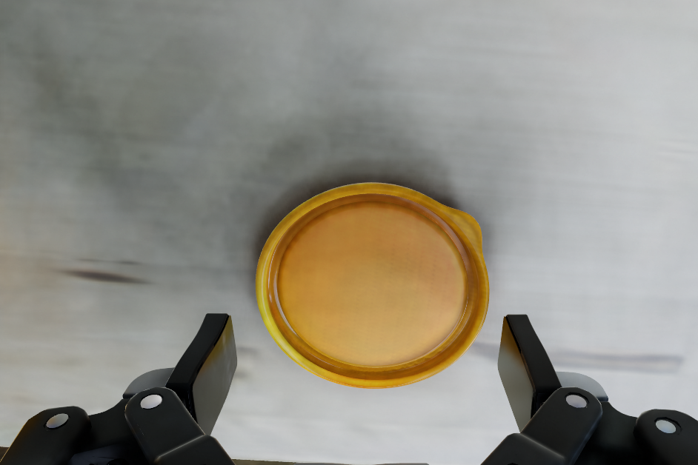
How far do the arm's fingertips sit from pixel column 90, row 274? 99 millimetres, roughly.
How far do the arm's fingertips sit from pixel column 69, row 292? 107 millimetres, roughly.
How far do the arm's fingertips sit from pixel column 467, row 45? 91 millimetres, roughly.
